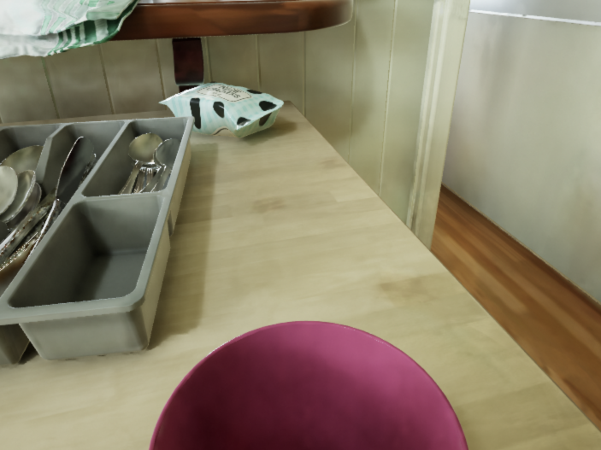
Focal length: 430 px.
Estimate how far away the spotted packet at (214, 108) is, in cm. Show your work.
Real span ≈ 13.8 cm
Endpoints: (166, 99), (274, 121)
Apparent span = √((274 − 166)² + (121 − 99)²) = 110 px
Depth = focal length × real span / apparent span = 430 × 13.8 / 110 = 53.9 cm
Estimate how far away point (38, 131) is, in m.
0.455
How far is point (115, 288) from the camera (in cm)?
28.4
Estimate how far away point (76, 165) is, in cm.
39.0
